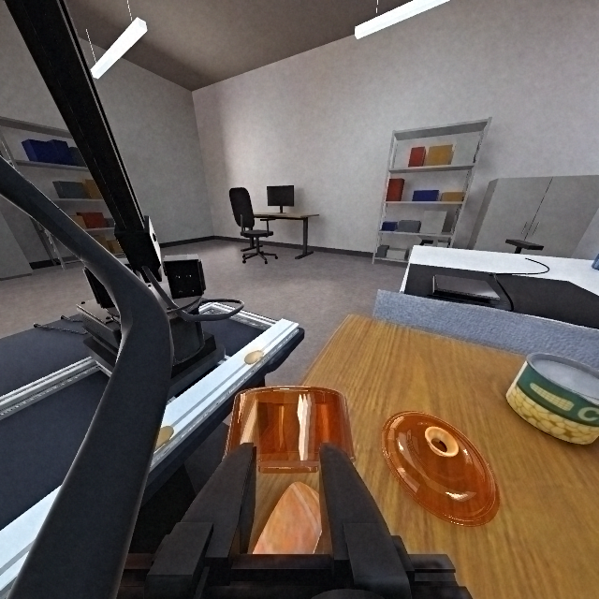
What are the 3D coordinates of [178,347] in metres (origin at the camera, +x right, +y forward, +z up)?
(-0.149, 0.255, -0.059)

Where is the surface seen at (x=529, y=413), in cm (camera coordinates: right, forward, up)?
(23.6, 21.3, -11.7)

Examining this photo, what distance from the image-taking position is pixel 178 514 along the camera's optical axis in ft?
1.513

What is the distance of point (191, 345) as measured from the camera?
26.9 cm

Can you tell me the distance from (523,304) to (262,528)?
23.52 inches

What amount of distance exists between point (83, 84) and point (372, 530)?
243 millimetres

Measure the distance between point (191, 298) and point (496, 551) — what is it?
0.335m

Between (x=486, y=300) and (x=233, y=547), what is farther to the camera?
(x=486, y=300)

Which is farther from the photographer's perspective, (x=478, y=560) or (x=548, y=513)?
(x=548, y=513)

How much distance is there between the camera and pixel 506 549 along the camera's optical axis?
0.448 ft

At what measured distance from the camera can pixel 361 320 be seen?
1.322ft

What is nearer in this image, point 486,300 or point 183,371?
point 183,371

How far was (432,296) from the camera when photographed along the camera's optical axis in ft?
1.540

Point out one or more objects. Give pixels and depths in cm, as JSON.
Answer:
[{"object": "corn can", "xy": [578, 429], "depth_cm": 19.0}, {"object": "dark grey square box", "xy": [468, 291], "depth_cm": 46.0}, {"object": "orange transparent lid", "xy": [427, 456], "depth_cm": 17.2}]

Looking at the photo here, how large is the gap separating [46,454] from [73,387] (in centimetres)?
10.5

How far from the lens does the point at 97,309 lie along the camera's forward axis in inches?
11.48

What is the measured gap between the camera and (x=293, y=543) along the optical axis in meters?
0.117

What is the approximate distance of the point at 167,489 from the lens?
0.420 metres
